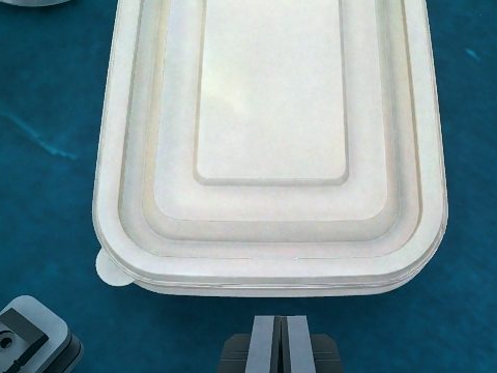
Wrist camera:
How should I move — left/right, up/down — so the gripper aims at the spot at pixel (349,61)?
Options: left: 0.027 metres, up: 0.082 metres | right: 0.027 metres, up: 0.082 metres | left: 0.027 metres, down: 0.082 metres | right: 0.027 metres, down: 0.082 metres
right: 0.027 metres, up: 0.082 metres
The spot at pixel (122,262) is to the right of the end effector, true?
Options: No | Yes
No
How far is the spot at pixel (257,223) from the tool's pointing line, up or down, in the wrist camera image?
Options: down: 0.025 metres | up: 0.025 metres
up: 0.025 metres
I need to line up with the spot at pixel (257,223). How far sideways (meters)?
left: 0.008 metres
